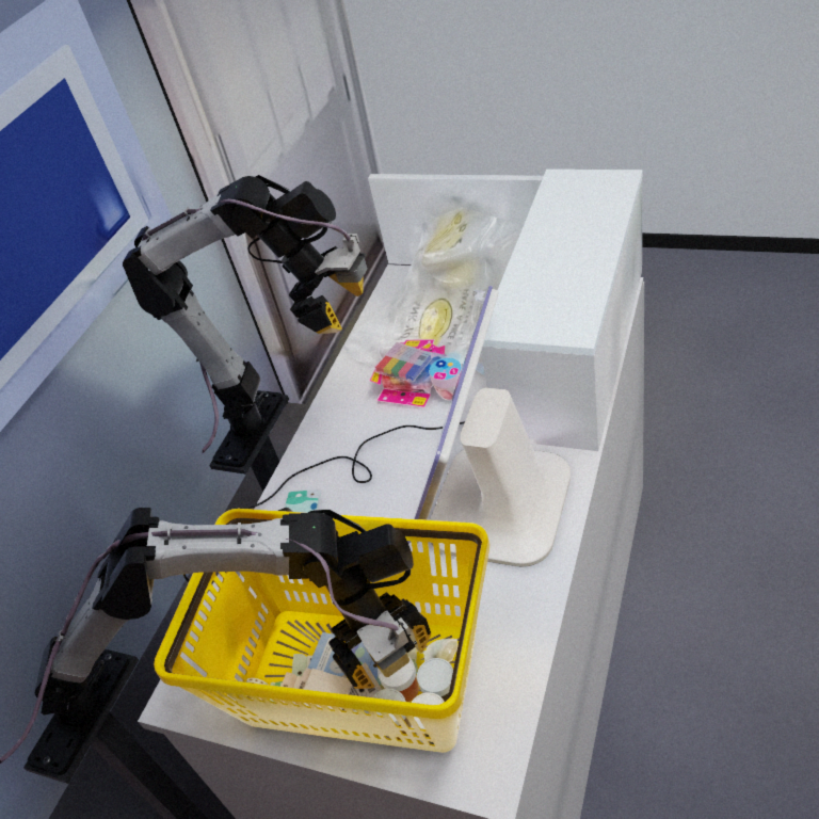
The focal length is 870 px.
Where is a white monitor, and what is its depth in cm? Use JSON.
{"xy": [506, 472], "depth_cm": 138.6}
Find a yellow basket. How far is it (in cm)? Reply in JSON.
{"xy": [219, 646], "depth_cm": 129.8}
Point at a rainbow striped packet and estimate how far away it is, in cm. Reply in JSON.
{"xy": [407, 357], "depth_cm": 175.7}
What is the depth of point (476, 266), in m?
1.853
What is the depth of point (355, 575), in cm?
119.7
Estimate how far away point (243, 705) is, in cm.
120.9
